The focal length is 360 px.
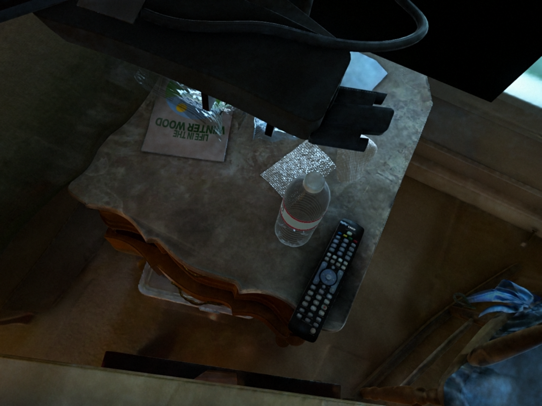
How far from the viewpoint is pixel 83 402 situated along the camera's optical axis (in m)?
0.37

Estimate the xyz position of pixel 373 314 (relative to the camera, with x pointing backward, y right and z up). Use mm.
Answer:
(-1132, 325, -352)

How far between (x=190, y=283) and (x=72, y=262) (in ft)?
1.78

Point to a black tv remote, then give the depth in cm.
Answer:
[314,309], 56.1 cm

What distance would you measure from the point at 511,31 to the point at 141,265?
104.1 cm

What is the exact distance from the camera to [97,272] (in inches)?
43.57

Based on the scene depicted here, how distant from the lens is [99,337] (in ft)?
3.40

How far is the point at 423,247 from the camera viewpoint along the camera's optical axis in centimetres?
123.6

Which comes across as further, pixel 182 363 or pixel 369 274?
pixel 369 274

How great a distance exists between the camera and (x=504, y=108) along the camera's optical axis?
0.94 meters

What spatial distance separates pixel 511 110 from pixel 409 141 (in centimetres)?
42.3

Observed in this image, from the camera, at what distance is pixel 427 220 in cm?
127.7

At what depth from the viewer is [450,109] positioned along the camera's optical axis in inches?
41.44

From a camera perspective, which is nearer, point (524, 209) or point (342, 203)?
point (342, 203)

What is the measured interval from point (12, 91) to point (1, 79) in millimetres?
24

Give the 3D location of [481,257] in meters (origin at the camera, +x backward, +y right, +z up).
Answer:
(-1.241, 0.730, -0.189)

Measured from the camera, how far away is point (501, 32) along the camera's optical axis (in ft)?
1.75

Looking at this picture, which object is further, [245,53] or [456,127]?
[456,127]

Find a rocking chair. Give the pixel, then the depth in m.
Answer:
(416, 396), 0.793 m

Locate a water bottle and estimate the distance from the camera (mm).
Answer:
[305,220], 493 mm
